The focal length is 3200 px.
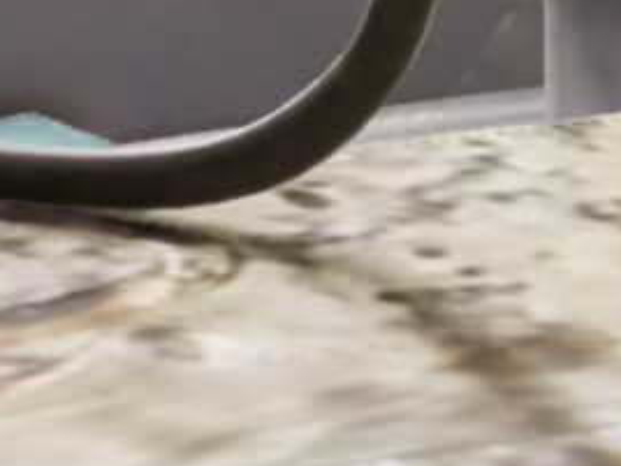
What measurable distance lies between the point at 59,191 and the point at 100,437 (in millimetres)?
68

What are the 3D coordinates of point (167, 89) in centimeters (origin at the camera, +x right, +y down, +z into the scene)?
(-4.2, -4.2, 93.3)

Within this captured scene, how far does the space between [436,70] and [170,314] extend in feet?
2.108

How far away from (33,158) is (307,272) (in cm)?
3.8

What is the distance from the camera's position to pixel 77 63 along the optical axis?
3.026 feet

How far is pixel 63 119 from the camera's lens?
0.923 m

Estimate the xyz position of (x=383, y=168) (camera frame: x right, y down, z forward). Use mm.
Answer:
(8, -8, 372)

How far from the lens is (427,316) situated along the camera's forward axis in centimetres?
32.0

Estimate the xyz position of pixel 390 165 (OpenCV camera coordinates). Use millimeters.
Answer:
(9, -8, 372)

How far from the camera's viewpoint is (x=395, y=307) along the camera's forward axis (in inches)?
12.70

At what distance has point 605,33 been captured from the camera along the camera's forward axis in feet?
1.878

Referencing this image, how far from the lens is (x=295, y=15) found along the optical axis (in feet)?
3.090

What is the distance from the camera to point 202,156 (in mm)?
342

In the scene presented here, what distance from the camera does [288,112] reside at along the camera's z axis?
33.2 centimetres

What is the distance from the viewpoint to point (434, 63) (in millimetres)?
959
